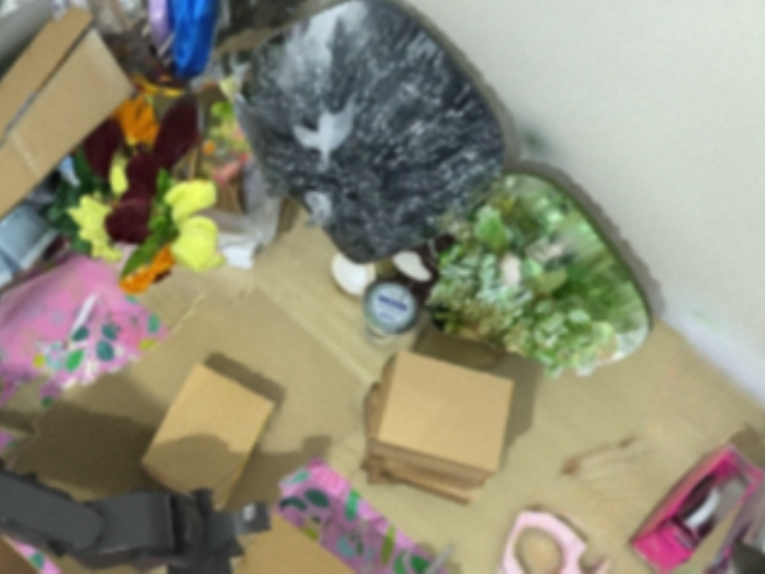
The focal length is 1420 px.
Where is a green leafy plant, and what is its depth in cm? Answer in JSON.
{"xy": [545, 253], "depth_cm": 177.9}
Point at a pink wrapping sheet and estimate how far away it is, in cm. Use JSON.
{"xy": [32, 313], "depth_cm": 185.3}
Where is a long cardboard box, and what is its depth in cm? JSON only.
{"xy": [81, 90], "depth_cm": 171.1}
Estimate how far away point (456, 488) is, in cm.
168.4
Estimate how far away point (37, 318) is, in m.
1.852
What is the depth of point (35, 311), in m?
1.855
